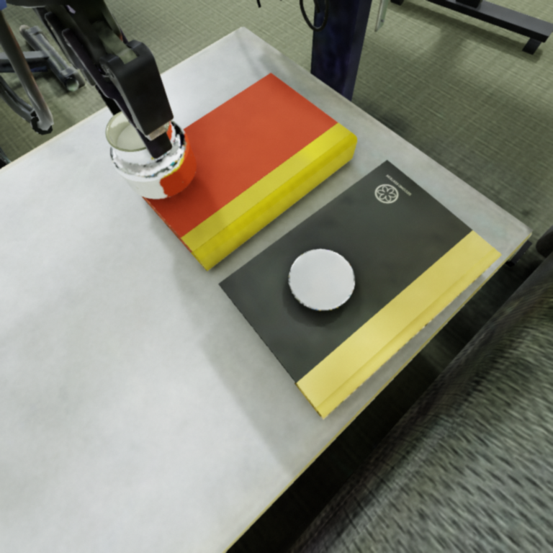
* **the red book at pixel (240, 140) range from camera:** 0.386 m.
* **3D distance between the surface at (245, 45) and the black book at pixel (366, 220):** 0.401 m.
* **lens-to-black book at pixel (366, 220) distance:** 0.333 m.
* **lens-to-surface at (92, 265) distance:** 0.379 m.
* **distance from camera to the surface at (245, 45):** 0.517 m.
